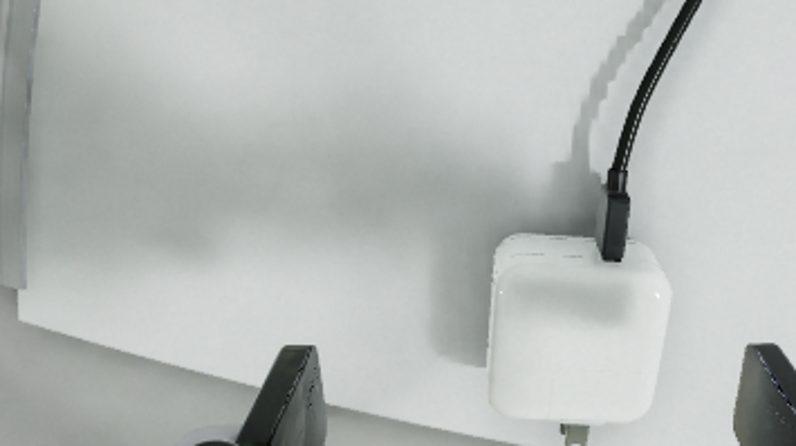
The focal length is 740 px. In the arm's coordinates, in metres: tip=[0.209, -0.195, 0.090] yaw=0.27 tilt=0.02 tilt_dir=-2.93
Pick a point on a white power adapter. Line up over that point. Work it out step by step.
White power adapter: at (570, 341)
Where the gripper would land: (526, 311)
Error right in the image ≈ 0.011 m
Error up in the image ≈ -0.009 m
Image right, in the arm's axes = (cos(yaw), sin(yaw)) = (cos(0.27), sin(0.27)) = (0.964, 0.267)
Image up, in the arm's axes = (-sin(yaw), cos(yaw)) = (-0.267, 0.964)
Move = error right × image right + error up × image up = 0.011 × (0.964, 0.267) + (-0.009) × (-0.267, 0.964) = (0.013, -0.006) m
Goal = tip + move = (0.209, -0.195) + (0.013, -0.006) = (0.222, -0.201) m
Length of the move = √(0.013² + (-0.006)²) = 0.014 m
Lined up to begin with (within 0.02 m)? 0.014 < 0.02, so yes
